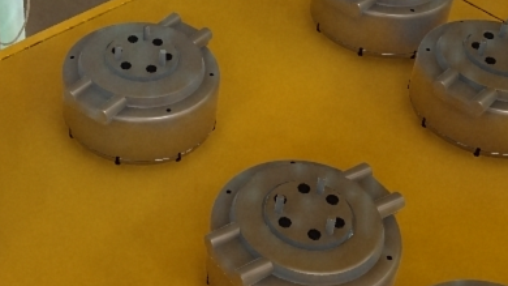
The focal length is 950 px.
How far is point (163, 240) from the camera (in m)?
0.507
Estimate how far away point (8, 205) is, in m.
0.524
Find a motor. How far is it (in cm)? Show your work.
Position in the image: (151, 115)
Edge pixels: (62, 109), (219, 78)
Size in the image = sqrt((219 - 62)^2 + (109 - 78)^2) = 160 px
Actual size ≈ 9.4 cm
Distance from the camera = focal length * actual size / size in the image = 950 * 9.4 / 160 = 55.8 cm
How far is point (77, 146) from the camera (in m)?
0.563
